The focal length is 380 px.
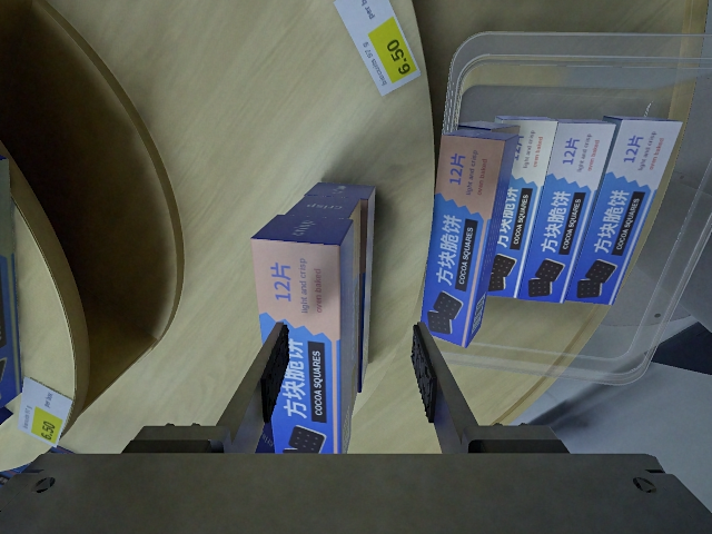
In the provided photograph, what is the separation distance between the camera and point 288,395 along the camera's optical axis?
27.4 centimetres

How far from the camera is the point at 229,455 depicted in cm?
10.0

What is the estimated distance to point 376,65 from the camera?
0.995ft

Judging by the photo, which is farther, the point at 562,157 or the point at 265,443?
the point at 265,443

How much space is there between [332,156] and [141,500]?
30.0 cm

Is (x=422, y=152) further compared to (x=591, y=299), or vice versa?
(x=591, y=299)

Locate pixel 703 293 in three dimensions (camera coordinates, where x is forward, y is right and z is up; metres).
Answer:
(0.494, 0.455, -0.034)

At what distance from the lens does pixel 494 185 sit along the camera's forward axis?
1.046 ft

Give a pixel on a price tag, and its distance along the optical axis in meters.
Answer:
(36, 415), 0.334 meters

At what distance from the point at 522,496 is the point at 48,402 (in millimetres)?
386

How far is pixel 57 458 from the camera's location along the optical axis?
3.88 inches

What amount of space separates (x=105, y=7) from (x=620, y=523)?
1.489 feet

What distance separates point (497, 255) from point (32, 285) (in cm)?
44.3

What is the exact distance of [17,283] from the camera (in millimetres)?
270

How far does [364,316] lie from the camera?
0.357 metres

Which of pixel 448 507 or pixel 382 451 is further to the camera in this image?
pixel 382 451

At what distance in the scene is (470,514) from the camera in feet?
0.274

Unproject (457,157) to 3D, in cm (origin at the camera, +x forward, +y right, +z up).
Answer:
(32.8, 8.8, 9.5)
